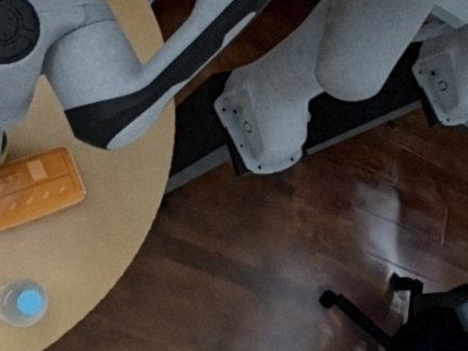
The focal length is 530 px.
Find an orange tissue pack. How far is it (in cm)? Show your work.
Pixel: (57, 188)
Endpoints: (16, 160), (37, 217)
Span in the image = sqrt((37 - 16)^2 + (217 - 160)^2) = 61 px
Real span: about 9.7 cm
Distance from the camera = focal length * real span / span in the image = 530 * 9.7 / 61 = 84.3 cm
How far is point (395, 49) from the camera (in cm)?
69.5
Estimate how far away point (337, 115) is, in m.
1.553
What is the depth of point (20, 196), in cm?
82.1
